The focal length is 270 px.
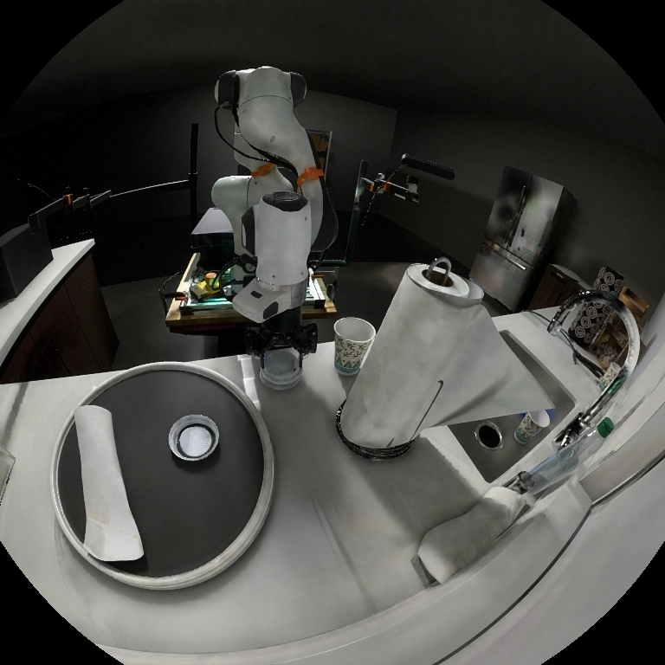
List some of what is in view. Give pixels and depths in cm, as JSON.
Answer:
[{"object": "white paper towel", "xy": [114, 524], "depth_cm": 24.1}, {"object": "paper towel roll", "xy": [465, 359], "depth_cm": 33.3}, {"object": "paper cup", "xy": [528, 429], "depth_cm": 64.0}, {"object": "dish soap bottle", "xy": [557, 467], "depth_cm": 32.5}, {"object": "tap spout", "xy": [614, 301], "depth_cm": 33.1}]

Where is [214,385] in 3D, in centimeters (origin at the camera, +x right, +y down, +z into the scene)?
(-24.1, 10.9, 50.8)

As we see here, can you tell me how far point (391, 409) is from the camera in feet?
1.161

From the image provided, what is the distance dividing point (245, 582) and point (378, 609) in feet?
0.638

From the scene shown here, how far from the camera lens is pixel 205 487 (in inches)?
13.57

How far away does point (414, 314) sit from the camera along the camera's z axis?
299 millimetres

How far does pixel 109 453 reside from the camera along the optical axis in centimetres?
30.9

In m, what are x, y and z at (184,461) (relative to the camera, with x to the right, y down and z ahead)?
(-0.249, 0.215, 0.370)

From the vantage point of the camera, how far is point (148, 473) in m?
0.333

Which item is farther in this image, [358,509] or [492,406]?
[358,509]

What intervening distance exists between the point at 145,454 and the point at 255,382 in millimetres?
277

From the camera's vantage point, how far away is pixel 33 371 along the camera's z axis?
61.2 cm

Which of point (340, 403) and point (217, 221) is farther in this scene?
point (217, 221)

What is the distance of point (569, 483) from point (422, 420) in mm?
334

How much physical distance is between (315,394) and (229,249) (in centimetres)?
73.6

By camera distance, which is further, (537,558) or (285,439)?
(285,439)

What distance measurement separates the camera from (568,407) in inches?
25.74

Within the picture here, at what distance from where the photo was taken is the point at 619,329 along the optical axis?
2.450 ft
